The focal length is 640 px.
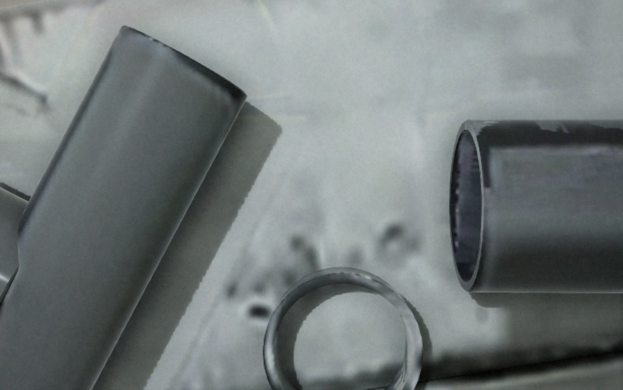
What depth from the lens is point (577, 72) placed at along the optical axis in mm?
125

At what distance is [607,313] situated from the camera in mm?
125

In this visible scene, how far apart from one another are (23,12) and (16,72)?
0.012 meters

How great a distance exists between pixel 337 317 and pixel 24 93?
0.076 meters

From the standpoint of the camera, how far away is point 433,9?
0.125 metres

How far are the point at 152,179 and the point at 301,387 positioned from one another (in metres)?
0.052

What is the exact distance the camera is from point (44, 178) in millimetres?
107

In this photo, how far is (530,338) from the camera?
0.126 m

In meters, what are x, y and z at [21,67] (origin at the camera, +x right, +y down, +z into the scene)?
(-0.057, -0.025, 0.127)

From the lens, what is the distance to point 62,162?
4.11 inches

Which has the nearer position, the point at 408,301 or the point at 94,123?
the point at 94,123

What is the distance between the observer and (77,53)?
12.7 cm

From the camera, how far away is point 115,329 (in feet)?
0.364

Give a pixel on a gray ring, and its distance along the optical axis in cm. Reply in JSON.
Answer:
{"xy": [369, 281], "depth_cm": 11.7}

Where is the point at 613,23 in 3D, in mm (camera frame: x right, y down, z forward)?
(59, -33, 125)

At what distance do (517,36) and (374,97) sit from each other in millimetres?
30

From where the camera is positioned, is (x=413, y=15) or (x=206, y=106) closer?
(x=206, y=106)
